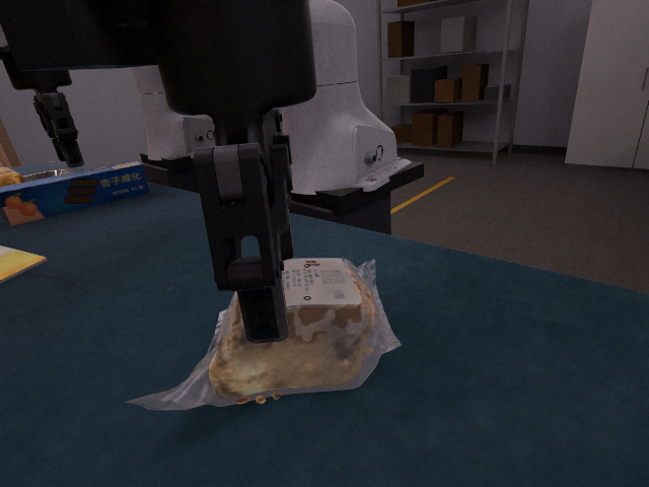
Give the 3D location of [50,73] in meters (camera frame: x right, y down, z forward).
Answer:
(-0.387, -0.240, 0.549)

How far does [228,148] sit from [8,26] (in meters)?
0.092

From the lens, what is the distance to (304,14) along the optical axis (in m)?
0.172

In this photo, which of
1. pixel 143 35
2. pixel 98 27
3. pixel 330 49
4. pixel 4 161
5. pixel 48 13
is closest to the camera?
pixel 48 13

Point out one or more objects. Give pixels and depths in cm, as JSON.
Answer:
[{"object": "blue long box", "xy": [105, 179], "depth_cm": 63.7}, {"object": "wrapped pastry packet", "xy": [326, 326], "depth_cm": 22.1}]

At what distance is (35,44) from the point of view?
14.6 cm

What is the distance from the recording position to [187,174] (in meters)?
0.892

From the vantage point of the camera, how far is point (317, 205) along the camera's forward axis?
0.549 metres

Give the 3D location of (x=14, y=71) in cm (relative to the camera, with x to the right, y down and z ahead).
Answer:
(-42.6, -23.7, 53.6)

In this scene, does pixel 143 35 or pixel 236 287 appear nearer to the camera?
pixel 236 287

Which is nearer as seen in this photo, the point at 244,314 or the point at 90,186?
the point at 244,314

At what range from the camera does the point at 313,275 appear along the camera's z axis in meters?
0.247

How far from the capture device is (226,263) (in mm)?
162

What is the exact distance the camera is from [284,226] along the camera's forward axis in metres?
0.188

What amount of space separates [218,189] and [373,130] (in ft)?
1.480

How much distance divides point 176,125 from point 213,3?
77.6cm

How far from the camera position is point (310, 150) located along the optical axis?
0.531 meters

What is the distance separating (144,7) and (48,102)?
1.572ft
